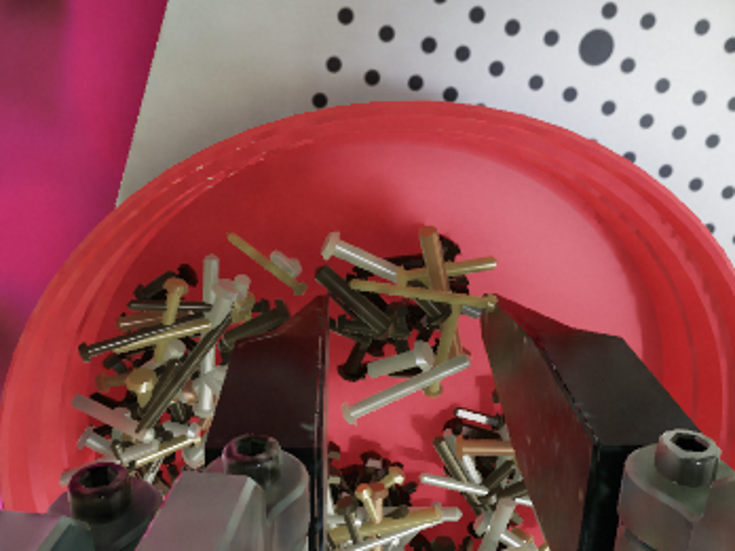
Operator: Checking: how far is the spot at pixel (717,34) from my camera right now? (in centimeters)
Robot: approx. 13.2 cm
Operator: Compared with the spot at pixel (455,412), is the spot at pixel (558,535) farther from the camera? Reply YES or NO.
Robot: NO
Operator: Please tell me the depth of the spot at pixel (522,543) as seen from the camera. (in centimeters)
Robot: approx. 14.9 cm
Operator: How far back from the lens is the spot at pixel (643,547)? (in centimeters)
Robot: approx. 6.8 cm
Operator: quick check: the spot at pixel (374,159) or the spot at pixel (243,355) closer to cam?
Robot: the spot at pixel (243,355)
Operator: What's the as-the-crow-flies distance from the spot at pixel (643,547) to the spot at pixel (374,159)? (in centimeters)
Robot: approx. 8.4 cm
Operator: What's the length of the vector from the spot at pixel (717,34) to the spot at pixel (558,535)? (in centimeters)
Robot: approx. 9.2 cm
